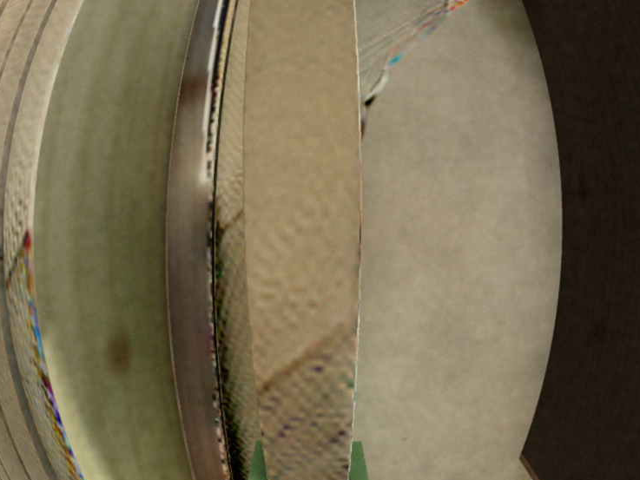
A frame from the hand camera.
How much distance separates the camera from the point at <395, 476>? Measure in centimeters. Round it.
32 centimeters

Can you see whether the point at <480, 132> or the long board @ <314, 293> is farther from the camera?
the point at <480, 132>

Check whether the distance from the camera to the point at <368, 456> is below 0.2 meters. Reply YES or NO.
NO

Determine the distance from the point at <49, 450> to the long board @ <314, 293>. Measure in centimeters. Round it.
15 centimeters

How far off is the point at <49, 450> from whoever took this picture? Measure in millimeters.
77 millimeters

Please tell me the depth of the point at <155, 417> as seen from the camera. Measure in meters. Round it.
0.14 meters

